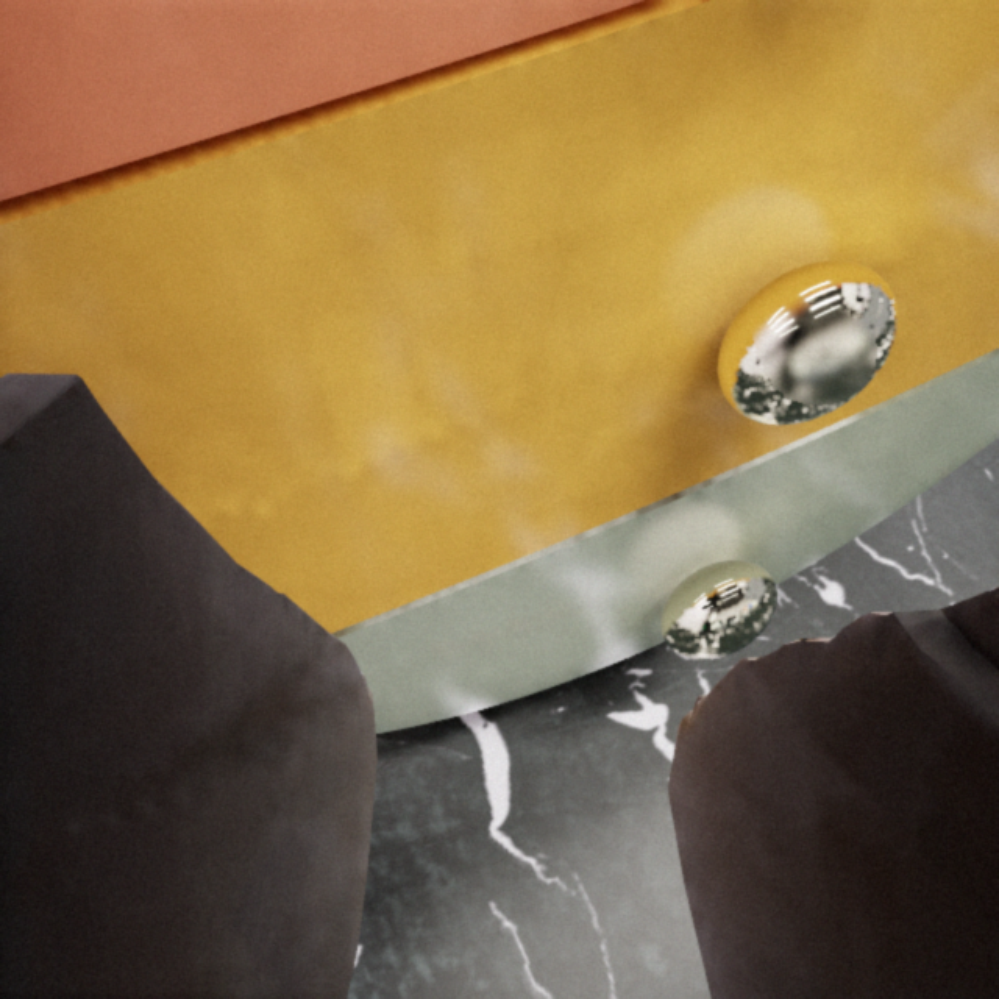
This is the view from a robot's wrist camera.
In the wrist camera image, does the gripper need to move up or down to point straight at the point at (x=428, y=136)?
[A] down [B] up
[B]
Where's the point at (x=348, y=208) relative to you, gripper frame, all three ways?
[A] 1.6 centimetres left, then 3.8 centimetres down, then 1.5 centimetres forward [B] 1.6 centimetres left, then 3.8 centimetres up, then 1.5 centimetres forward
[B]
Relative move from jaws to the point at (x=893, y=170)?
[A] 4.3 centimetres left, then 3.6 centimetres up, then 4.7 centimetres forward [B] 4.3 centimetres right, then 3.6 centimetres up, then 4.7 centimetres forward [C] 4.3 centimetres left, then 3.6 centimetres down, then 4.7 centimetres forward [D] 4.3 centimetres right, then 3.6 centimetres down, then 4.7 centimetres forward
[B]
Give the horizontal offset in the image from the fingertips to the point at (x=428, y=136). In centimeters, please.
0.9 centimetres left
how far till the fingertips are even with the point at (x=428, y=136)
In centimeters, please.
1.6 centimetres
